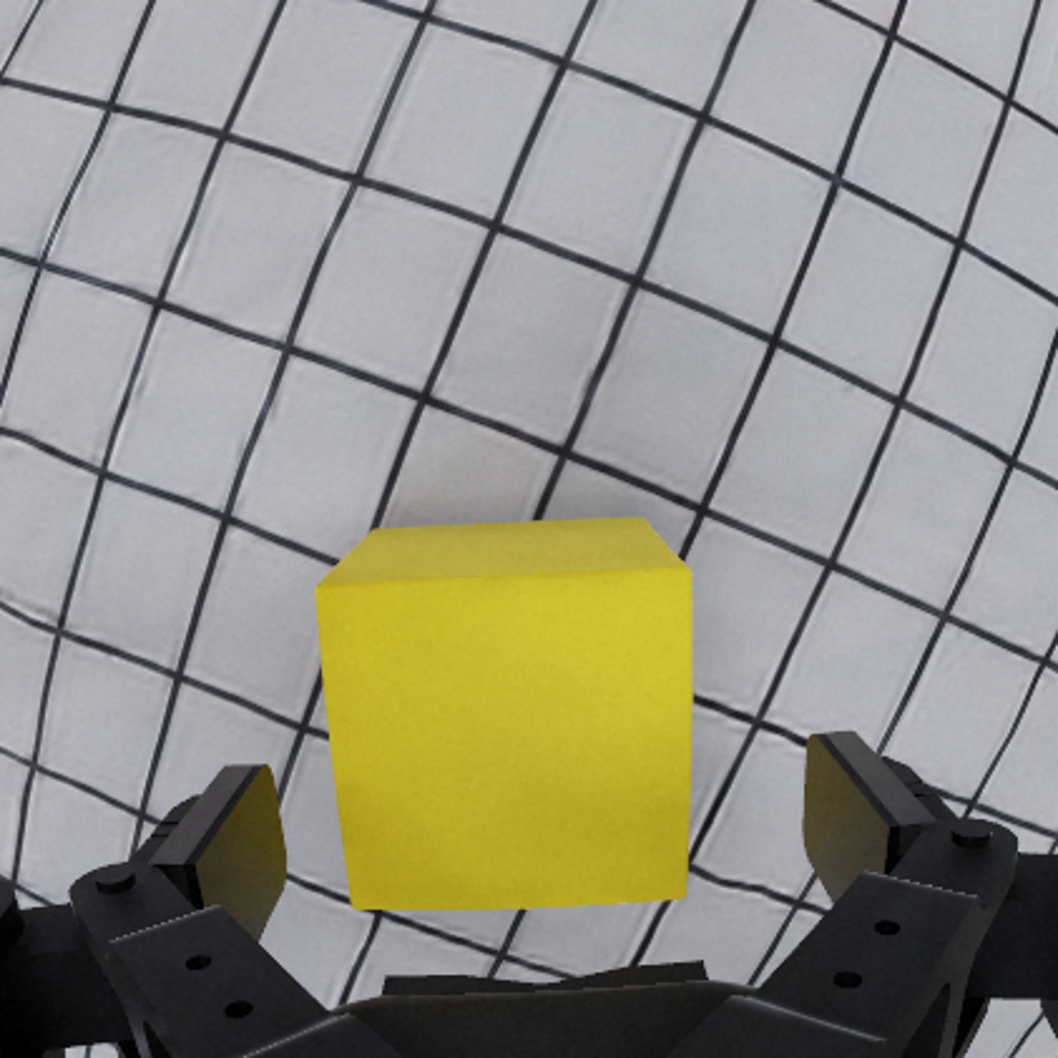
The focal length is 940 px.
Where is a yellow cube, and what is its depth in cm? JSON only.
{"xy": [574, 772], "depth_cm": 17.9}
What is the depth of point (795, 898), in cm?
26.0
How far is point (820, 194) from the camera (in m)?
0.219
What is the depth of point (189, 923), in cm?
8.3
